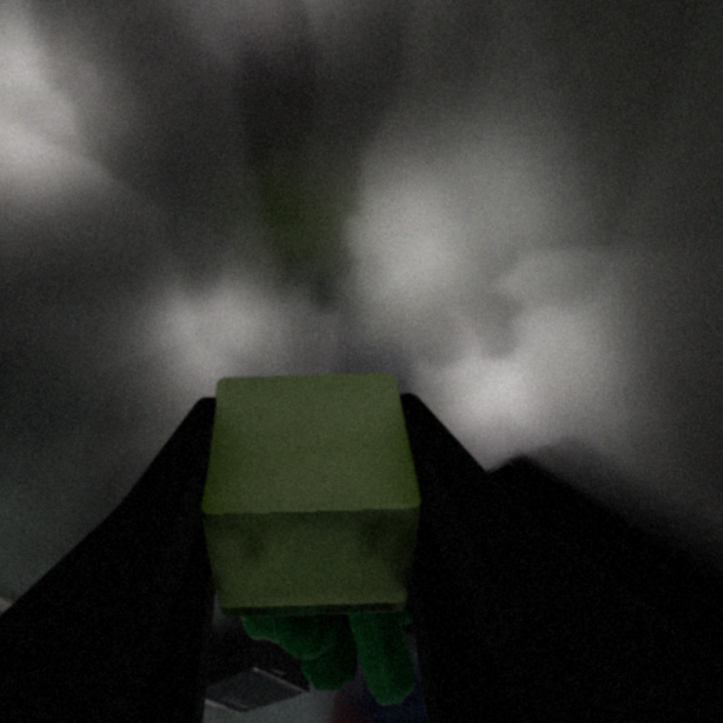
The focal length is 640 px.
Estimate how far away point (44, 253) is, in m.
0.134
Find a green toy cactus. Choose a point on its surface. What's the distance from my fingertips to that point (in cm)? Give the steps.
Where the fingertips would meet: at (307, 421), depth ≈ 11.2 cm
Green toy cactus: at (320, 523), depth ≈ 8.9 cm
Forward = object depth - fingertip depth = 8.9 - 11.2 = -2.3 cm
Right of the fingertips ≈ 0.2 cm
Down from the fingertips ≈ 1.1 cm
Distance = sqrt(forward^2 + right^2 + down^2) = sqrt((-2.3)^2 + 0.2^2 + 1.1^2) = 2.6 cm
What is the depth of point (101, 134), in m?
0.117
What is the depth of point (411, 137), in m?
0.118
